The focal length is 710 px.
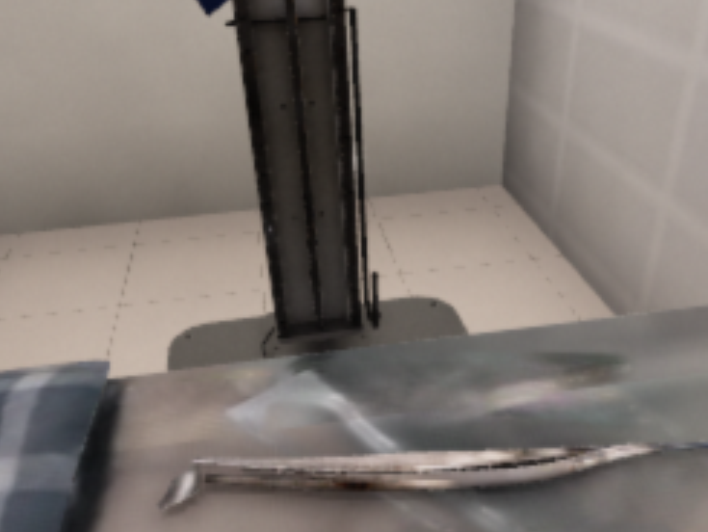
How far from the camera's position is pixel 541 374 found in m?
0.225

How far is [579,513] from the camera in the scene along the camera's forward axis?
17.4cm

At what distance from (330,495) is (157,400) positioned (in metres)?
0.070

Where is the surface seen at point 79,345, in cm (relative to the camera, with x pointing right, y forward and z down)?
(-74.0, 191.4, 23.2)

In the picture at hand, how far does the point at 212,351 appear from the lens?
1212 millimetres

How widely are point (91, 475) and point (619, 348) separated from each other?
0.562 feet

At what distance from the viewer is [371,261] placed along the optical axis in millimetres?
2270

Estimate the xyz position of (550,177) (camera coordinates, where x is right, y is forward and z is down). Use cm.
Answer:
(62.5, 230.2, -25.5)

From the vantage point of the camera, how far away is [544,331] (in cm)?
24.6

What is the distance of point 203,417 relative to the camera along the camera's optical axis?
214 mm

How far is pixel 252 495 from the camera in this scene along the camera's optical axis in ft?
0.610

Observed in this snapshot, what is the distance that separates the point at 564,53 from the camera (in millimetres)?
2135
